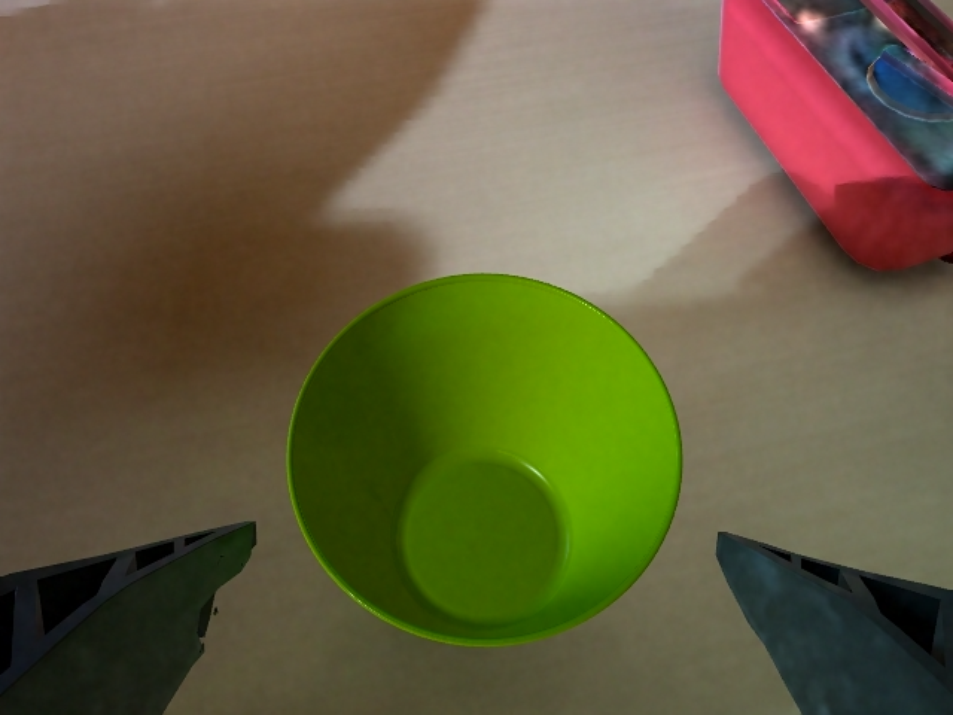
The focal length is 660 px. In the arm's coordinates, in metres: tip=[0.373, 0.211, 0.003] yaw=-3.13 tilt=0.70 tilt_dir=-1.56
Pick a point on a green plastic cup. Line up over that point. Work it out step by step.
Green plastic cup: at (542, 480)
Going straight down, the gripper lands at: (482, 607)
Offset right in the image ≈ 0.018 m
Offset up in the image ≈ 0.039 m
Image right, in the arm's axes = (cos(yaw), sin(yaw)) = (cos(-3.13), sin(-3.13)) = (-1.000, -0.012)
Image up, in the arm's axes = (-sin(yaw), cos(yaw)) = (0.012, -1.000)
Move = offset right × image right + offset up × image up = 0.018 × (-1.000, -0.012) + 0.039 × (0.012, -1.000) = (-0.018, -0.039) m
Target = tip + move = (0.373, 0.211) + (-0.018, -0.039) = (0.355, 0.172) m
Distance to move = √((-0.018)² + (-0.039)²) = 0.043 m
Lined up before the move (within 0.02 m)? 0.043 ≥ 0.02, so no
